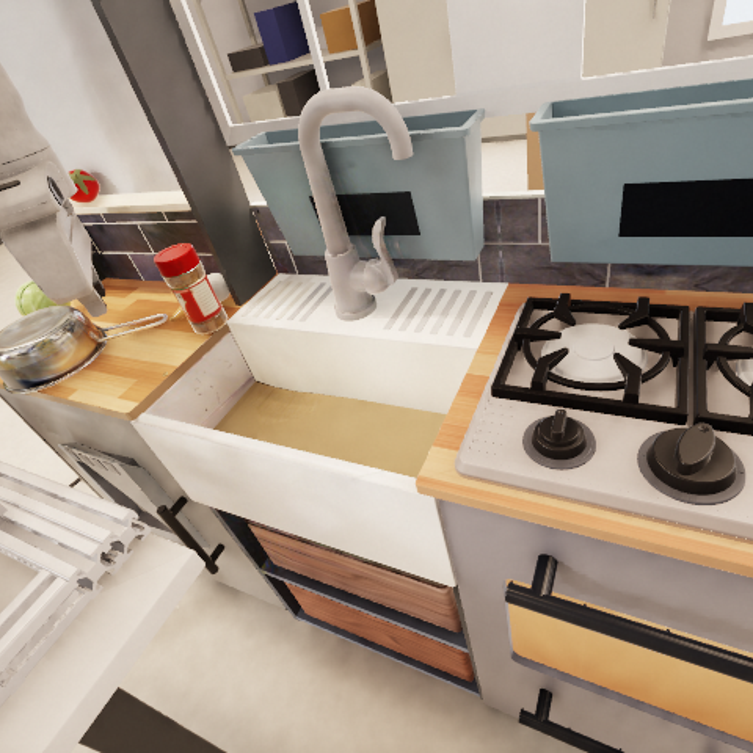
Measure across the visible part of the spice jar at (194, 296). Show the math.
Physical size ≈ 7.9 cm
Edges: (183, 273), (212, 332)
Size in pixels = √((212 - 183)² + (332 - 273)²) = 66 px
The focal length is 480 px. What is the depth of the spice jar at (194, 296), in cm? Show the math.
Depth = focal length · physical size / size in pixels = 480 · 7.9 / 66 = 57.5 cm
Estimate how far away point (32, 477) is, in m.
0.42
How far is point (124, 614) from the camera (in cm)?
33.6
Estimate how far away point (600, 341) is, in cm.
39.8
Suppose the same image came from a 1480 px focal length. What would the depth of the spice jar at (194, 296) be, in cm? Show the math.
Depth = focal length · physical size / size in pixels = 1480 · 7.9 / 66 = 177.2 cm
